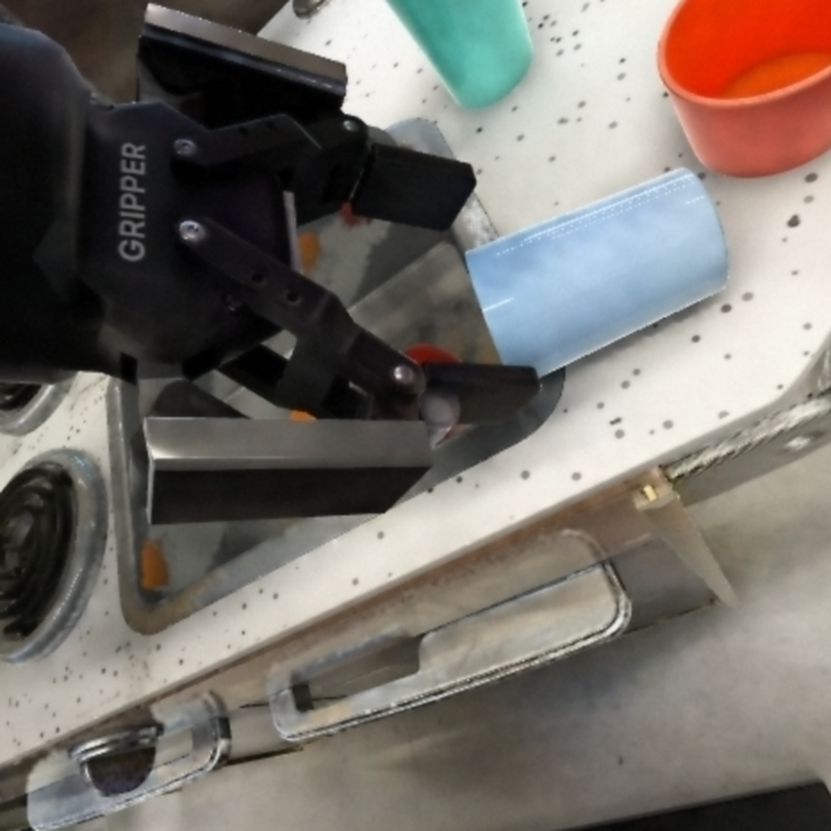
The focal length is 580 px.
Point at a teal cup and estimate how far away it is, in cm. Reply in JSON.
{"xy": [482, 54], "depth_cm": 23.6}
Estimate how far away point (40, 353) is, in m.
0.120
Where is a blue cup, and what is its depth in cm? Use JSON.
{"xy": [639, 268], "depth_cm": 16.3}
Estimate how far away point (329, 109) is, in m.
0.179
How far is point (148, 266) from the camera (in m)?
0.127
